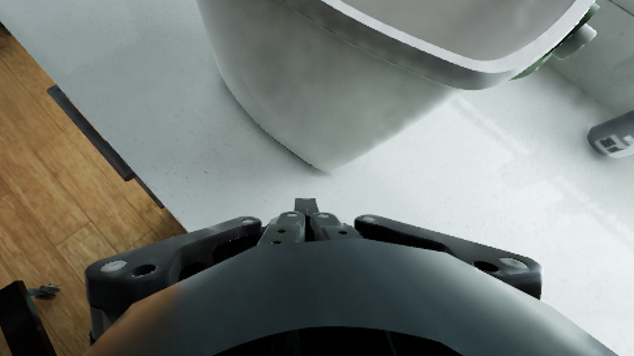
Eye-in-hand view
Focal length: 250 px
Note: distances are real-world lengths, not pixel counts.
Q: how far apart point x=592, y=74 and point x=467, y=76
Round it. Say it as you would aloud.
A: fifty-six centimetres
Q: If you measured from the camera, would point x=15, y=73 or point x=592, y=74 be closer?
A: point x=592, y=74
Q: ok so point x=489, y=184 and point x=235, y=30, which one is further away from the camera in this shot
A: point x=489, y=184
Q: What's the depth of point x=93, y=30 in this frame? Round it. Say it as you would aloud.
A: twenty-seven centimetres
Q: Is point x=46, y=170 nearer the camera than point x=467, y=76, or is it the reverse?
A: point x=467, y=76
